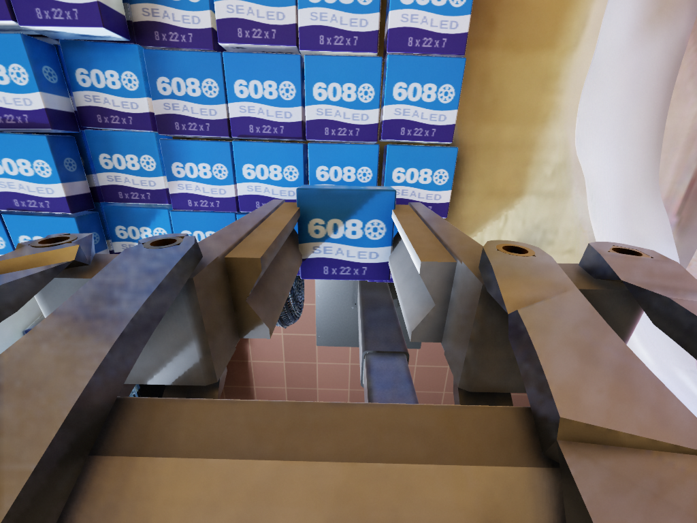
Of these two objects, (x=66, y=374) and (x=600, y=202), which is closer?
(x=66, y=374)

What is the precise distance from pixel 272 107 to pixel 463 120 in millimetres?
97

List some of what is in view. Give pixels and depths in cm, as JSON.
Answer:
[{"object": "blue box", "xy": [335, 231], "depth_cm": 10.4}]

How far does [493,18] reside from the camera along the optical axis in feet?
0.43

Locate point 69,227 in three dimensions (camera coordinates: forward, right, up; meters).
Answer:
(0.137, -0.138, 0.017)

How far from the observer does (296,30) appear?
122mm

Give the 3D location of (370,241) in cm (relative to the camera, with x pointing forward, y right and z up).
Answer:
(10.5, 0.8, 0.8)

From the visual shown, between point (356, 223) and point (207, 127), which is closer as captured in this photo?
point (356, 223)

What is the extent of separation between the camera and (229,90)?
0.13 meters

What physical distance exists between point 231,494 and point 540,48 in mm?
194

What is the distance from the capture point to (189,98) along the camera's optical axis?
0.430ft

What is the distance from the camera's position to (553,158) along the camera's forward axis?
151 mm

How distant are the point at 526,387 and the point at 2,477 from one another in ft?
0.12

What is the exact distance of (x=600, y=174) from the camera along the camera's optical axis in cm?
12.4

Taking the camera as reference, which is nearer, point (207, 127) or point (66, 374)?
point (66, 374)

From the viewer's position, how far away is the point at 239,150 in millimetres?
138

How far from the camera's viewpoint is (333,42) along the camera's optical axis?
0.12 meters

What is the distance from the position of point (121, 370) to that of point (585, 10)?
210 millimetres
